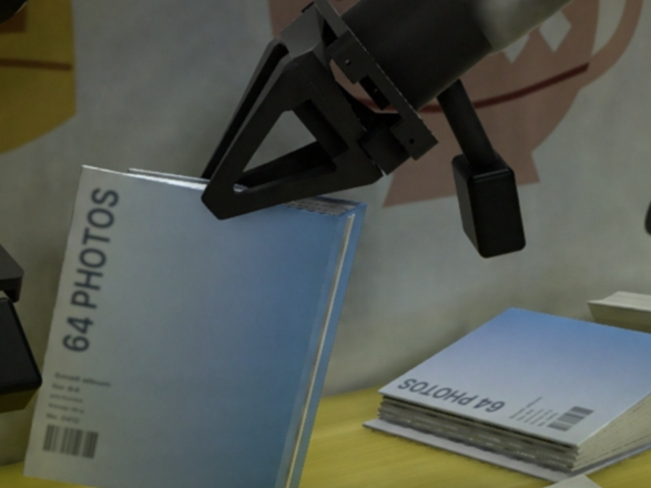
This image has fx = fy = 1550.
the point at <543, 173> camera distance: 100.8 cm
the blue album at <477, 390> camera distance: 88.4 cm
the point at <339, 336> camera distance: 96.7 cm
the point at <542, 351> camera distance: 91.3 cm
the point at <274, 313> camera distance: 72.5 cm
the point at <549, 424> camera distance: 82.7 cm
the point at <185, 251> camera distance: 71.2 cm
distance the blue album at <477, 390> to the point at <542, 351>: 5.5 cm
